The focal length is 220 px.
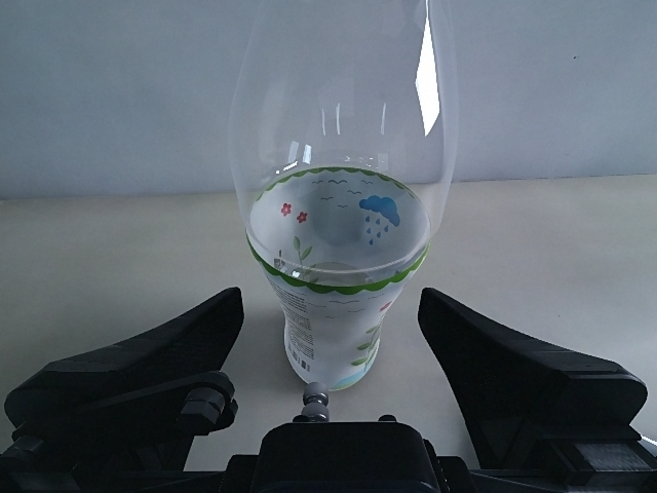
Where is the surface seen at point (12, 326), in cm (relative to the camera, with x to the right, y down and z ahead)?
(-27.2, 6.9, 19.2)

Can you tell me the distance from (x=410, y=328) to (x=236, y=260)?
191 millimetres

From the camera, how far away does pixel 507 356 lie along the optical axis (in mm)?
65

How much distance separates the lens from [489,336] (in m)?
0.07

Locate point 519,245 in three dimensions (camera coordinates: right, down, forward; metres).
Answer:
(0.236, -0.001, 0.275)

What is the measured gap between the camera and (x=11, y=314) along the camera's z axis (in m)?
0.20

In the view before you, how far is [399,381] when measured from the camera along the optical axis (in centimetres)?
17.0

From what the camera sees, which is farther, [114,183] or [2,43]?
[114,183]

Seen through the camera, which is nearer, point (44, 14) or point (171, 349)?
point (171, 349)

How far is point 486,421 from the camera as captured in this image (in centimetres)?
7.4

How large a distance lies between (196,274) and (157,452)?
19.5 cm

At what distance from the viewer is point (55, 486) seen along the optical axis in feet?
0.16

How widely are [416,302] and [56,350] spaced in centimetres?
30.7

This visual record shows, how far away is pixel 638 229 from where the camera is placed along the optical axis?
302mm

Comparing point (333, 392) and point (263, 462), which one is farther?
point (333, 392)

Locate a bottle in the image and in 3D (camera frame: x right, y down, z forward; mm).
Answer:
(315,129), at (-2, -20, 39)

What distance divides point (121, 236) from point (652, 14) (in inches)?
25.88

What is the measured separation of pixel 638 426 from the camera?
154 millimetres
